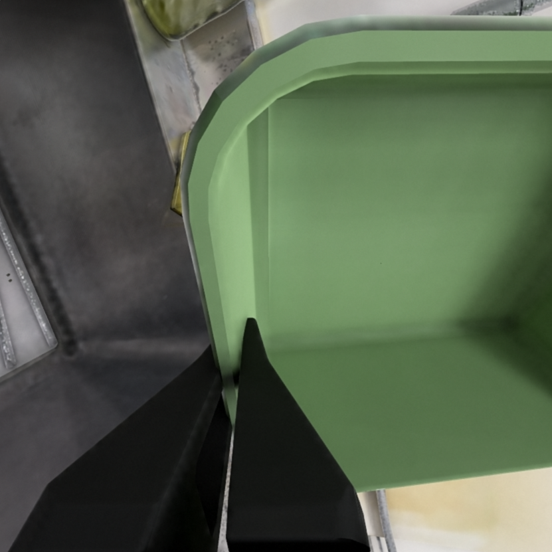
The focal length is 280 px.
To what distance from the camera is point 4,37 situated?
0.306 m

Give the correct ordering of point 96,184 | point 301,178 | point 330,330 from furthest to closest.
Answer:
1. point 96,184
2. point 330,330
3. point 301,178

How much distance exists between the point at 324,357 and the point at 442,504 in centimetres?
36.2

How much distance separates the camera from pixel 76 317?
1.417ft

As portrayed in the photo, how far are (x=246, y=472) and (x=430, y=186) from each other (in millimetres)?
176

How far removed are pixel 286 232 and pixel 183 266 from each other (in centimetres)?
19.8

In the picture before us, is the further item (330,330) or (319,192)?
(330,330)

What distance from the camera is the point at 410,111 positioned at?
0.442 ft

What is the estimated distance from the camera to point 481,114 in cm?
14.0

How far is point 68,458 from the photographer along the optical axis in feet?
0.801

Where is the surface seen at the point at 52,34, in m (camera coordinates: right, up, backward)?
(-0.251, 0.273, -0.284)

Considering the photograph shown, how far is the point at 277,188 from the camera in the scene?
15.4 centimetres

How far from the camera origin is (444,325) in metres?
0.263

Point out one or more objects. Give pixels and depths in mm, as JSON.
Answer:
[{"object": "wire drying rack", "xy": [386, 530], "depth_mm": 439}]

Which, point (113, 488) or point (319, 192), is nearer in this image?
point (113, 488)

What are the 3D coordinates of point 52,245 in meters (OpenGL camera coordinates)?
(-0.330, 0.048, -0.399)

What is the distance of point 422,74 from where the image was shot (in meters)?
0.119

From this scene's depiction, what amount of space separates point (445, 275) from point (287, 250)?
0.130 m
